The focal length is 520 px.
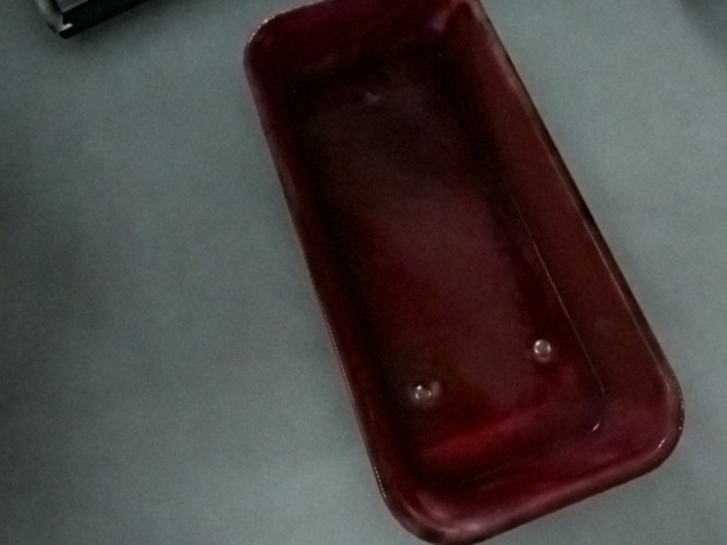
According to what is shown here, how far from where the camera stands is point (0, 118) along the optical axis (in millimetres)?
148

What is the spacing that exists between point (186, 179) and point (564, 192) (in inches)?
3.84

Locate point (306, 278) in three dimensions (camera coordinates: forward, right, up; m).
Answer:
(0.132, -0.014, -0.001)

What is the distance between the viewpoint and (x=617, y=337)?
0.287 feet

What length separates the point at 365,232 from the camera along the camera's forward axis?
107 mm

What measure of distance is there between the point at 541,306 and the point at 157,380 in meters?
0.089

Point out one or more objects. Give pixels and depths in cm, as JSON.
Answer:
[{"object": "red wagon", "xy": [529, 315], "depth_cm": 10.1}]

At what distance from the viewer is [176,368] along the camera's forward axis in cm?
12.8

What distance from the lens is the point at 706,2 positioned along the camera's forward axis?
0.480ft

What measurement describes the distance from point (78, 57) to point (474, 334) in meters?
0.138

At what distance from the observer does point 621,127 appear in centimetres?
13.8

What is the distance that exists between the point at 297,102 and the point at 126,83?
65 millimetres

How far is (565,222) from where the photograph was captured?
0.091m

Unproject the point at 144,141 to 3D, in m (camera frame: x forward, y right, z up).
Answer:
(0.144, -0.060, 0.037)

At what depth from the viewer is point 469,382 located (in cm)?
9.8
